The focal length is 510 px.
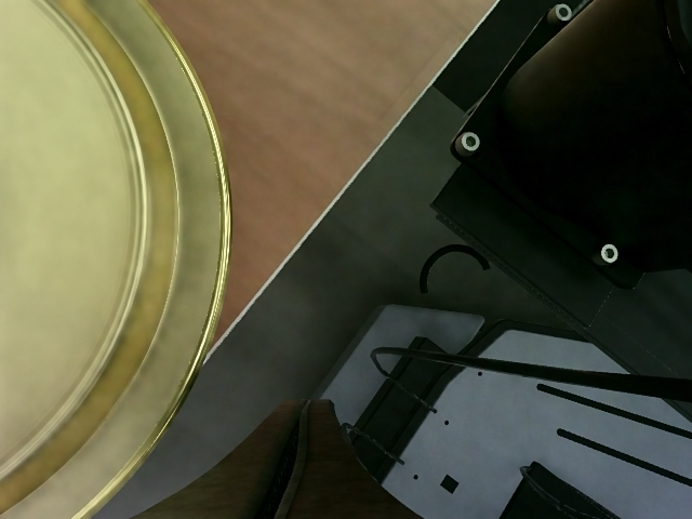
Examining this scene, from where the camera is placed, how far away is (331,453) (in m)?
0.08

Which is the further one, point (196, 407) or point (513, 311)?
point (513, 311)

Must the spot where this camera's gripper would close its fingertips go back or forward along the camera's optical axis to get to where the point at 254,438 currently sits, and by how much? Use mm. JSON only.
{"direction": "back", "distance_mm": 26}

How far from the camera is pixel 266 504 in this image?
0.225 feet

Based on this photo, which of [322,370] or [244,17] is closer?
[244,17]

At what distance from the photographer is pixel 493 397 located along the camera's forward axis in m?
0.67

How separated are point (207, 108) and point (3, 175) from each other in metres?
0.05

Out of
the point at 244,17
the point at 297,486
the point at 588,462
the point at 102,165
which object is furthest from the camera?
the point at 588,462

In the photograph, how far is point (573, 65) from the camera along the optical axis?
15.4cm

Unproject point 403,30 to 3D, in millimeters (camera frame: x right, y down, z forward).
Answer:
(24, -96, 215)

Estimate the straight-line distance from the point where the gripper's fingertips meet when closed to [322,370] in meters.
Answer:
0.83

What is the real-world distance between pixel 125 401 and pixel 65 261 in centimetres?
3.4

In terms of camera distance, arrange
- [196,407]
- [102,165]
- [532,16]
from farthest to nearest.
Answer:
[196,407] → [532,16] → [102,165]

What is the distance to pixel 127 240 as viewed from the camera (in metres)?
0.11

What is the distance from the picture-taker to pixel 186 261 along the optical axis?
11.9 cm

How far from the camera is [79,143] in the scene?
0.376 feet

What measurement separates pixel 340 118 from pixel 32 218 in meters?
0.12

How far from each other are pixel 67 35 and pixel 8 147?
0.03 m

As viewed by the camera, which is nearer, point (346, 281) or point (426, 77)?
point (426, 77)

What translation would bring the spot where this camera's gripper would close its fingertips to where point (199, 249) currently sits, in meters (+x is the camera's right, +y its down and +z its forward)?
(-0.027, -0.043, 0.003)

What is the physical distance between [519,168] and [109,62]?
14.2 centimetres

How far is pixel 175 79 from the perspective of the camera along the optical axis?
0.404 feet

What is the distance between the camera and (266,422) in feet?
0.32

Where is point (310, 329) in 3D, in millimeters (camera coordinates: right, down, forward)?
(-64, 126, 931)

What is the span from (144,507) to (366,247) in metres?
0.58

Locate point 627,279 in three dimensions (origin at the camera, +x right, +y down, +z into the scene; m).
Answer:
(0.113, 0.008, 0.206)

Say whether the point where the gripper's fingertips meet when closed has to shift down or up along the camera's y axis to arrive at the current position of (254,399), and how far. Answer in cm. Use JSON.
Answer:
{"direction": "down", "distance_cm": 20.5}
